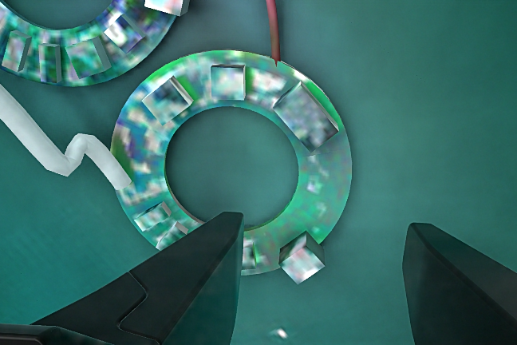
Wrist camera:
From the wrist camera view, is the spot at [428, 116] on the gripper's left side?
nope
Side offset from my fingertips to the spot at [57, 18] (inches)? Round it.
2 in to the left
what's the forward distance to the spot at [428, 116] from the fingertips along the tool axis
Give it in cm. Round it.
3 cm
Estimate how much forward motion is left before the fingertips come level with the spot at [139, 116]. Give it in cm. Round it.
3 cm
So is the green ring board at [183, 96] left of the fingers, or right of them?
left
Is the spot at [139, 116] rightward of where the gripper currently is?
nope
